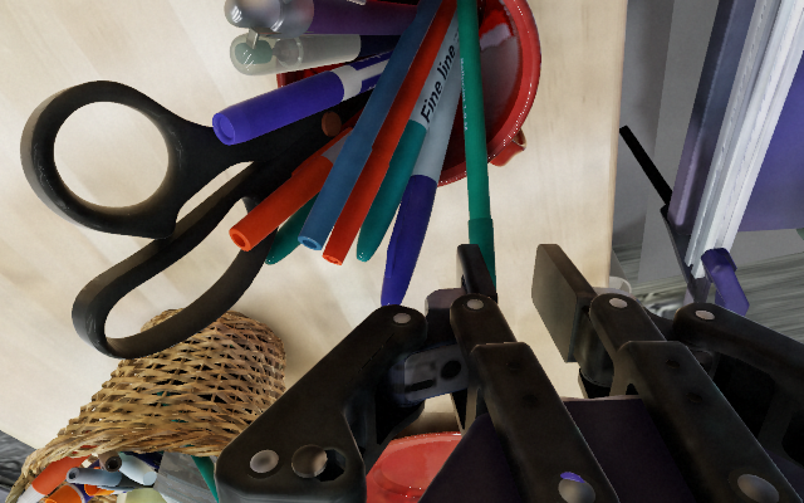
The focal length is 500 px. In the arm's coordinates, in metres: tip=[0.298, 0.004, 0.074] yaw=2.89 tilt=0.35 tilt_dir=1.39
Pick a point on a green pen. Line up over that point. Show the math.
Green pen: at (470, 35)
Where the gripper would land: (493, 225)
Error right in the image: about -0.004 m
Error up in the image: about 0.045 m
Image right, in the arm's axes = (cos(yaw), sin(yaw)) = (cos(2.89), sin(2.89)) = (-0.969, 0.249)
Image up, in the arm's axes = (-sin(yaw), cos(yaw)) = (-0.249, -0.969)
Move = error right * image right + error up * image up = -0.004 * (-0.969, 0.249) + 0.045 * (-0.249, -0.969) = (-0.007, -0.045) m
New position = tip + move = (0.298, 0.004) + (-0.007, -0.045) = (0.291, -0.041) m
Distance to move = sqrt((-0.007)^2 + (-0.045)^2) = 0.046 m
Lined up before the move (within 0.02 m)? 0.046 >= 0.02, so no
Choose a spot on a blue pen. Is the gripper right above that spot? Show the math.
Blue pen: at (385, 86)
Where the gripper would land: (493, 225)
Error right in the image: about -0.039 m
Error up in the image: about 0.042 m
Image right, in the arm's axes = (cos(yaw), sin(yaw)) = (cos(2.89), sin(2.89)) = (-0.969, 0.249)
Image up, in the arm's axes = (-sin(yaw), cos(yaw)) = (-0.249, -0.969)
Move = error right * image right + error up * image up = -0.039 * (-0.969, 0.249) + 0.042 * (-0.249, -0.969) = (0.027, -0.050) m
New position = tip + move = (0.298, 0.004) + (0.027, -0.050) = (0.325, -0.046) m
Distance to move = sqrt(0.027^2 + (-0.050)^2) = 0.057 m
Lined up (within 0.02 m)? 0.057 >= 0.02, so no
